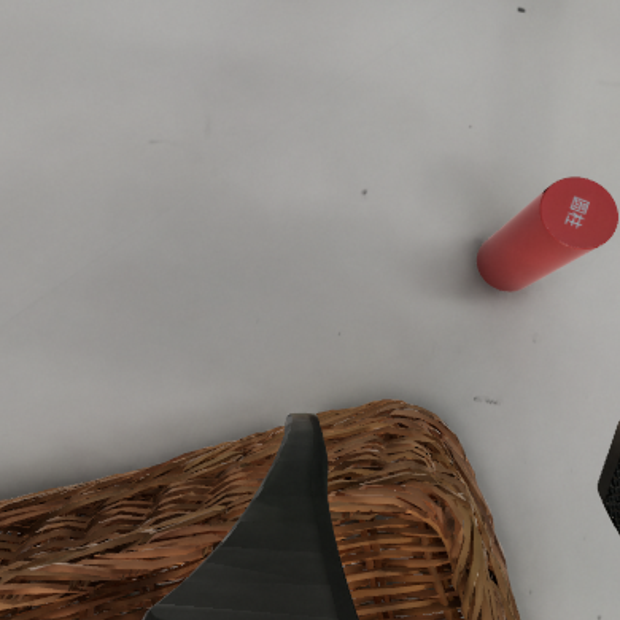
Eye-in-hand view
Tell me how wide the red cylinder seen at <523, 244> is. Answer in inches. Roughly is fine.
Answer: 1 inch
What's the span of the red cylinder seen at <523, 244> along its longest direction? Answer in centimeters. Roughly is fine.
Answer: 6 centimeters
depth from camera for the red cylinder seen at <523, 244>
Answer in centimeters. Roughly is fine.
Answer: 22 centimeters
